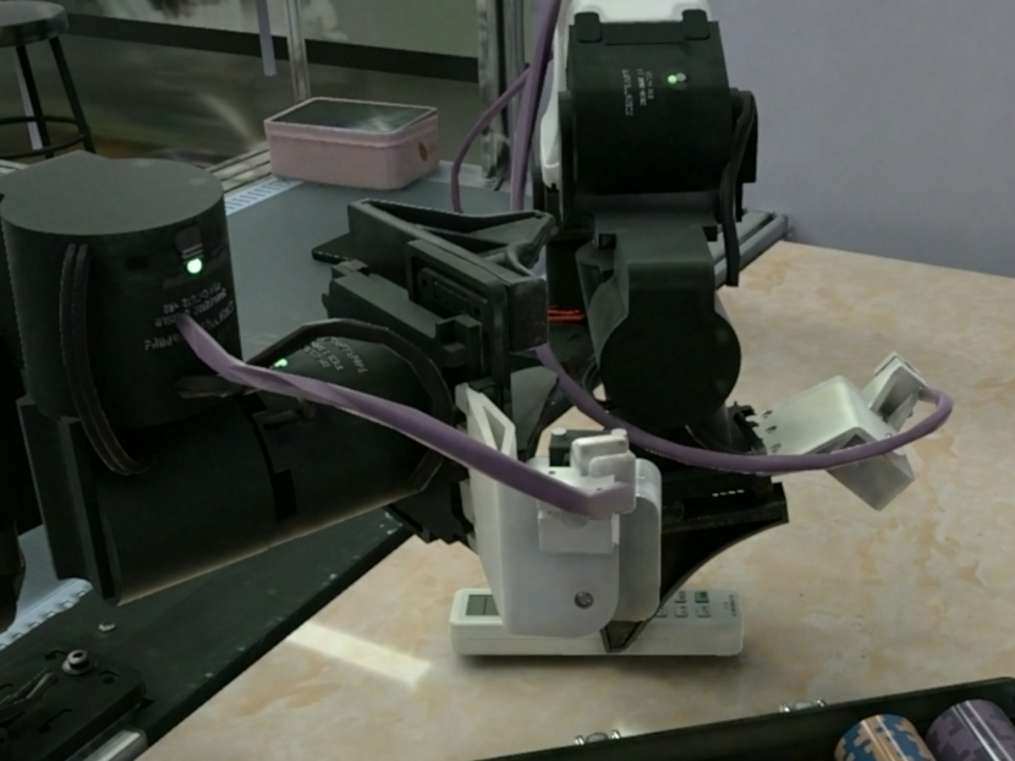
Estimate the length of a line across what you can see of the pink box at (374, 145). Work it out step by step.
Physical size ≈ 17.6 cm
Opposite edges: (266, 136), (438, 151)
Size in the image = √((438 − 266)² + (151 − 136)²) = 173 px
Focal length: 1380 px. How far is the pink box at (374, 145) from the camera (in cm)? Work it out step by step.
Depth = focal length × physical size ÷ size in the image = 1380 × 17.6 ÷ 173 = 140.4 cm
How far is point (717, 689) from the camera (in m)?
0.687
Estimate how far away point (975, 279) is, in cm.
116.6
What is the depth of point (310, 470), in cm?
41.0
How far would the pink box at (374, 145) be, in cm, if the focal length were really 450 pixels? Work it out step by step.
Depth = focal length × physical size ÷ size in the image = 450 × 17.6 ÷ 173 = 45.8 cm
